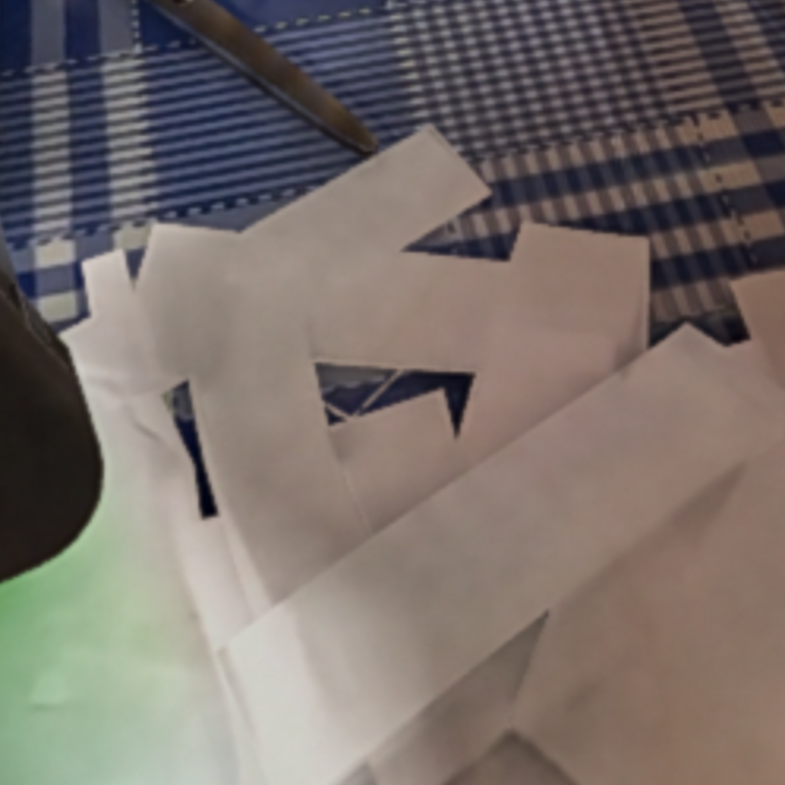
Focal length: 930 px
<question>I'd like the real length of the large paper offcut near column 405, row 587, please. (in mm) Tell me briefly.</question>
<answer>Around 134 millimeters long.</answer>
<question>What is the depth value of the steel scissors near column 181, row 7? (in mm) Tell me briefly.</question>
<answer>Approximately 281 millimeters.</answer>
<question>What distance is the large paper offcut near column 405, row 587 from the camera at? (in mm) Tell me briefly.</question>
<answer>Depth: 189 millimeters.</answer>
